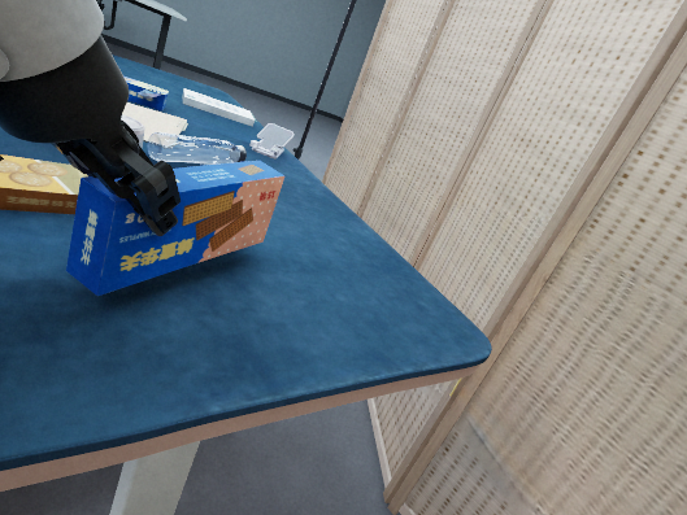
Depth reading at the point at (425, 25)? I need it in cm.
approx. 154.6 centimetres

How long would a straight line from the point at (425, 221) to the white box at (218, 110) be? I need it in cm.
approx. 72.8 centimetres

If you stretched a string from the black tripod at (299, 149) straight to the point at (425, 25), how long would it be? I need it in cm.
approx. 77.3 centimetres

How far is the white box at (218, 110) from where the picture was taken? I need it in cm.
approx. 115.3 centimetres

